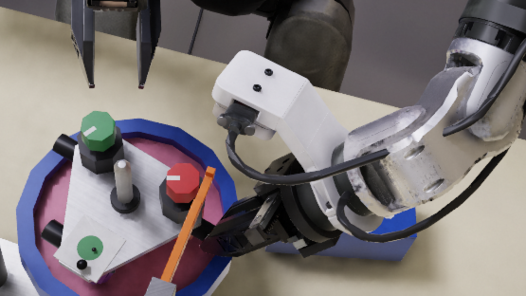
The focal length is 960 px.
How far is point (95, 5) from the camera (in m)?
0.696
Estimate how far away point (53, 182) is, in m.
0.718
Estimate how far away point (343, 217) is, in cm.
56.9
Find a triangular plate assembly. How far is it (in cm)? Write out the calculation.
Position in the image: (127, 198)
Edge pixels: (84, 279), (142, 150)
Span in pixels = sqrt((142 - 84)^2 + (279 - 150)^2) = 141 px
Physical span: about 9.6 cm
Distance from the camera = focal length * physical span / span in pixels = 960 * 9.6 / 141 = 65.4 cm
